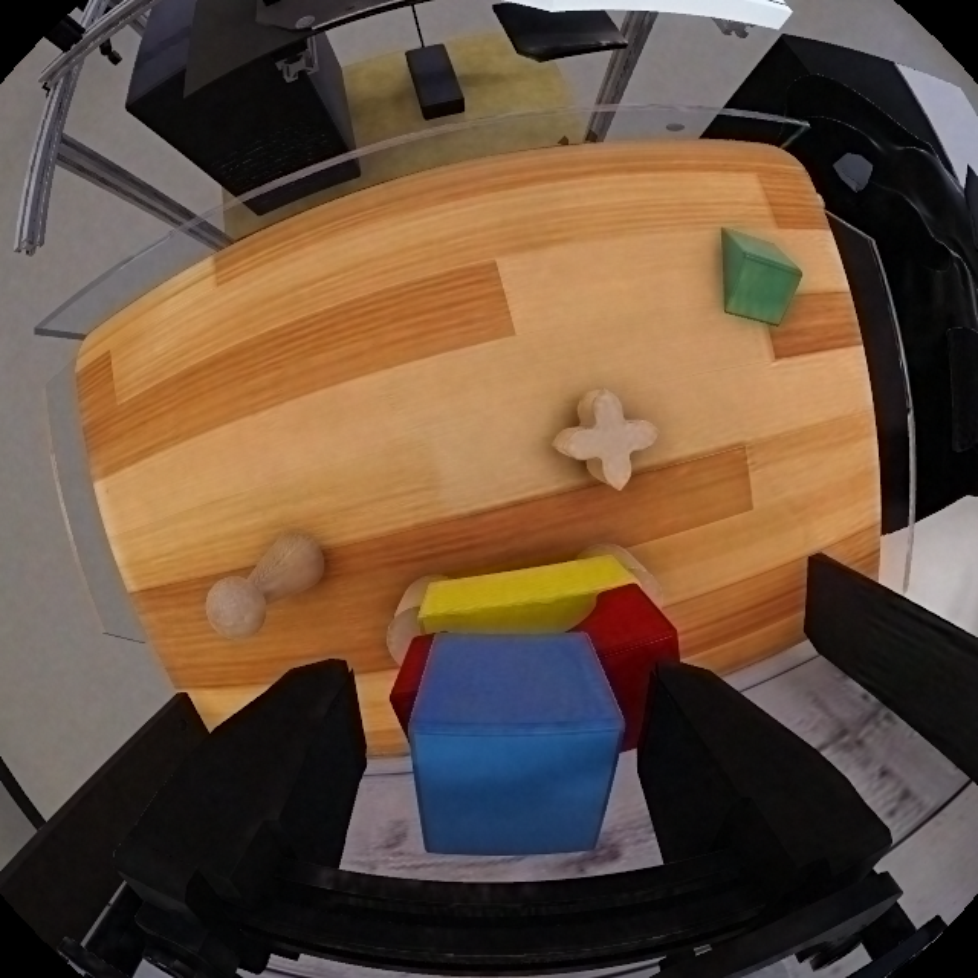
How big is the sideways gap from the hand to the point at 608,466, and which way? Answer in inches.
Answer: right by 1.4 inches
Does the ray from the fingers go within 0.8 inches of the point at 605,471? (yes/no)
Answer: no
In gripper coordinates, how is the green triangular block near 746,291 offset from the fingertips? Answer in inches.
Answer: right by 3.9 inches, up by 4.3 inches, forward by 3.4 inches
Robot: what's my move to the wooden cross block near 608,445 in my own frame, on all axes? Answer in inches.
Answer: right by 1.4 inches, up by 1.8 inches, forward by 2.8 inches
Looking down the gripper's axis, how far ahead of the tips is the point at 109,460? Answer in inches.
Answer: 3.8 inches
